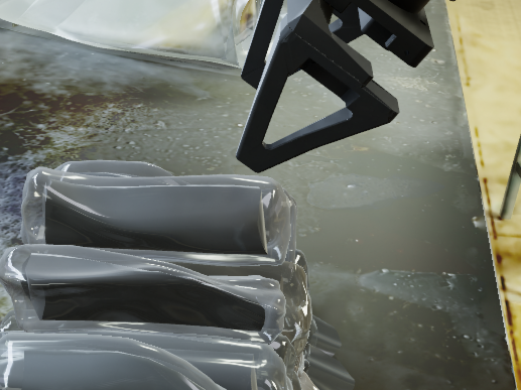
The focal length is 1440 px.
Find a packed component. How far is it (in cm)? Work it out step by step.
Location: (149, 211)
Endpoints: (21, 212), (290, 222)
Apparent size = √((290 − 21)² + (222 − 212)²) = 269 px
Real size ≈ 14.6 cm
Distance = focal length × real size ÷ apparent size = 1440 × 14.6 ÷ 269 = 78.2 cm
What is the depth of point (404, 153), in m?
1.341
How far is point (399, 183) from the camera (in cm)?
128.3
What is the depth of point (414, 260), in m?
1.159
